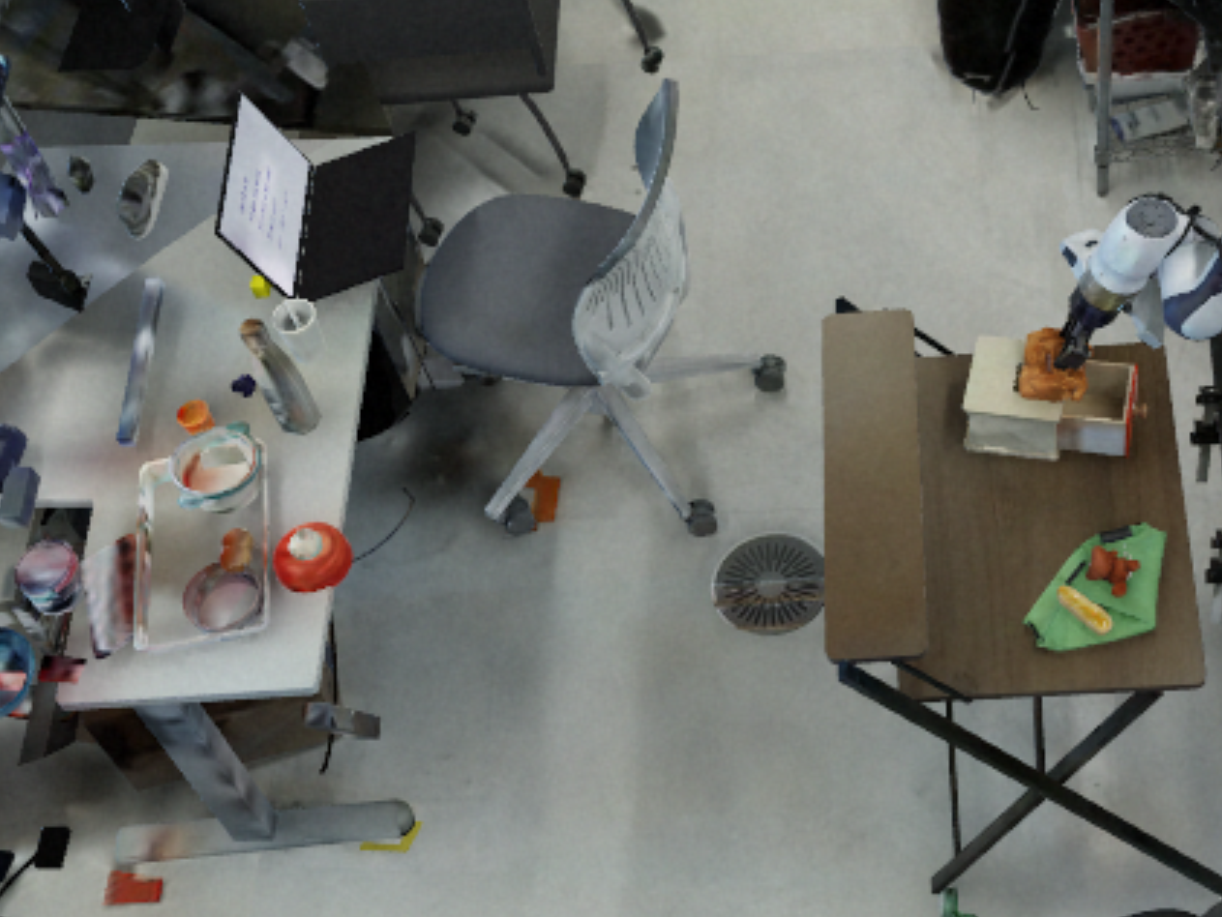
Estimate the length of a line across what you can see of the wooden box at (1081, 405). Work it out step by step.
True size: about 28.1 cm
Endpoints: (967, 391), (1146, 414)
Apparent size = sqrt((1146 - 967)^2 + (414 - 391)^2) = 180 px
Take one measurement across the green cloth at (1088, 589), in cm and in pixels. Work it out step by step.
True size: about 18.8 cm
Endpoints: (1036, 601), (1160, 574)
Apparent size = sqrt((1160 - 1036)^2 + (601 - 574)^2) = 127 px
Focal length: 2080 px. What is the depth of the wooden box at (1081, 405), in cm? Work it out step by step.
Depth = focal length * true size / apparent size = 2080 * 28.1 / 180 = 324.7 cm
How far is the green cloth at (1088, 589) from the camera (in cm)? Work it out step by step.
Depth = focal length * true size / apparent size = 2080 * 18.8 / 127 = 307.9 cm
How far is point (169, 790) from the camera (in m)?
3.881
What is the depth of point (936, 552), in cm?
318.2
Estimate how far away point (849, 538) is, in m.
3.064
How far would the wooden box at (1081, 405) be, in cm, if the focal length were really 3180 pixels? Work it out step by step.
Depth = focal length * true size / apparent size = 3180 * 28.1 / 180 = 496.4 cm
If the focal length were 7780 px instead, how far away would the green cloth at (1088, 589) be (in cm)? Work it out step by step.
Depth = focal length * true size / apparent size = 7780 * 18.8 / 127 = 1151.7 cm
